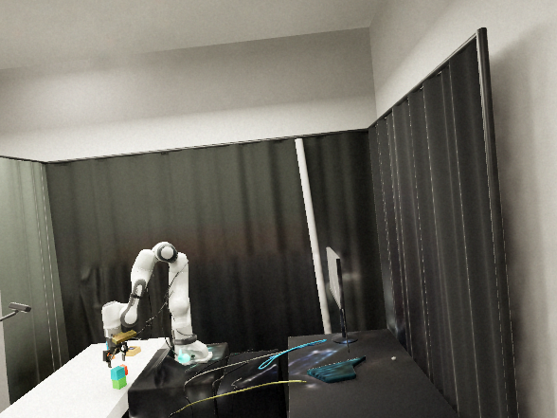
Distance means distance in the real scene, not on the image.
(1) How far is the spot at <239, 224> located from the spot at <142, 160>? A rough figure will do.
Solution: 0.9 metres
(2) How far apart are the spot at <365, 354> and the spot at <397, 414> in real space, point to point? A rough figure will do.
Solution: 0.7 metres
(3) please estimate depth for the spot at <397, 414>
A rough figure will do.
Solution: 1.7 metres
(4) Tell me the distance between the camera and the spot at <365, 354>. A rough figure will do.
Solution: 2.4 metres
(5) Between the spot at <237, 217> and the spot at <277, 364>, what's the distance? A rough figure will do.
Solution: 1.2 metres
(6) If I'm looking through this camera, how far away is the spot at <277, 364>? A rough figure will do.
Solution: 2.3 metres
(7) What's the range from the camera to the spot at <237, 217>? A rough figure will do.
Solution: 3.0 metres
